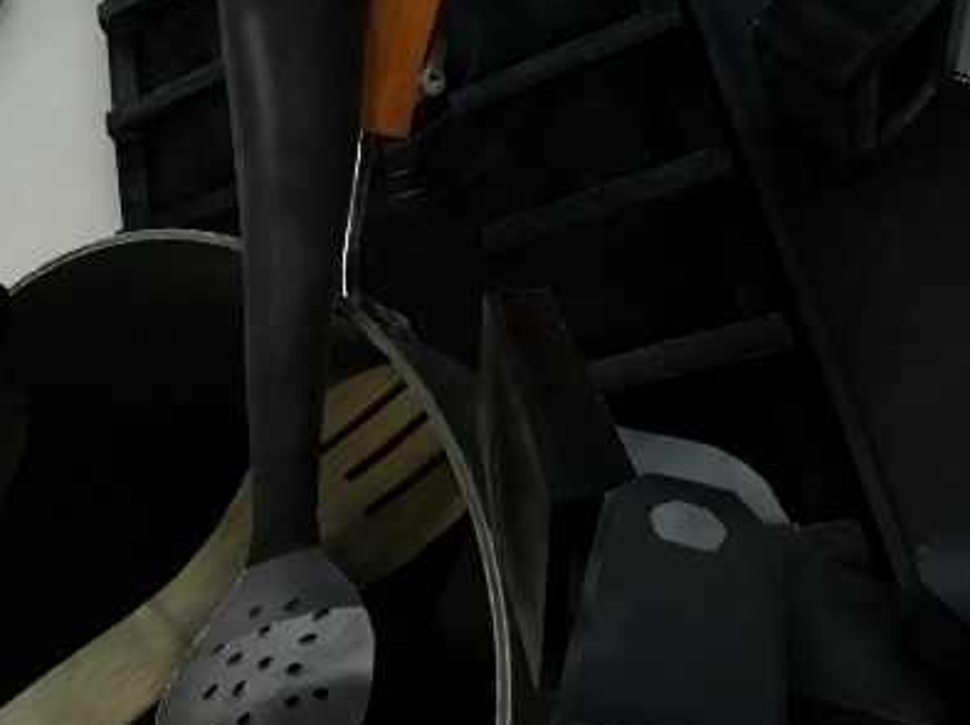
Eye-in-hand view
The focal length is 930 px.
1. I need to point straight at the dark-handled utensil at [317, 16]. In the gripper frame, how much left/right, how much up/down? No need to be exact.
1 cm to the right, then 3 cm up.
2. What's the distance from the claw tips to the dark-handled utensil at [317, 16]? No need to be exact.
7 cm.
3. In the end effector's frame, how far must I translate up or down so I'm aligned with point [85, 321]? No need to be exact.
8 cm down.
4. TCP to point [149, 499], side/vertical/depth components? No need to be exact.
6 cm to the left, then 17 cm down, then 18 cm forward.
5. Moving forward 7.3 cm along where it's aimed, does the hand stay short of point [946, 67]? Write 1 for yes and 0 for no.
1
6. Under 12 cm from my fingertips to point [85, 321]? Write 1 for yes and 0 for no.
0
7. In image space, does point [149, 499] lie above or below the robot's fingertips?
Below.
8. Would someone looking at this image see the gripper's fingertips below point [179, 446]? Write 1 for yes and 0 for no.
0.
